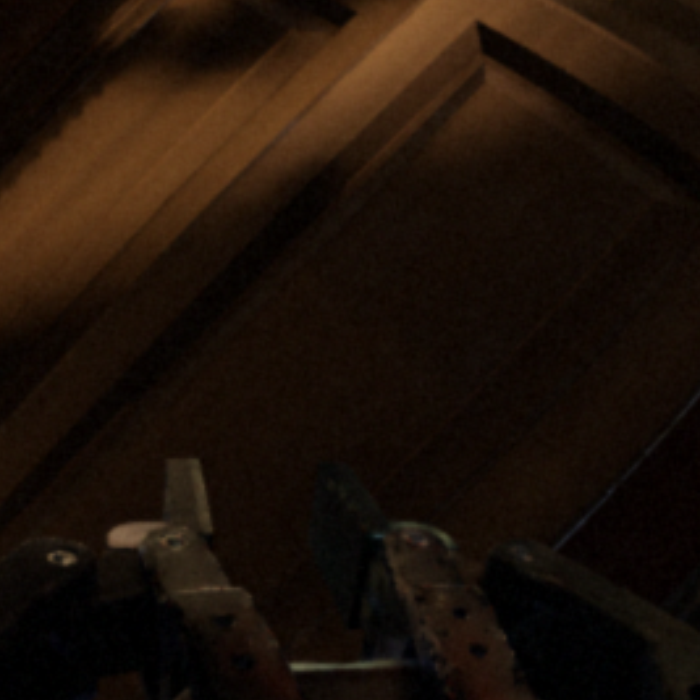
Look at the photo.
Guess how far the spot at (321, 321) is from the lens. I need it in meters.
It's about 0.199 meters away.
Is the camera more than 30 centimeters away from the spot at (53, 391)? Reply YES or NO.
NO
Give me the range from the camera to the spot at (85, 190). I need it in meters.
It's 0.277 meters away.
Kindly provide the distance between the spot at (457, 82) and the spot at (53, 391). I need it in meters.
0.153 meters or so.
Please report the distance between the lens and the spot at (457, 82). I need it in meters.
Looks like 0.221 meters.
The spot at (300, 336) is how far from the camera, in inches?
Somewhere near 7.8 inches.
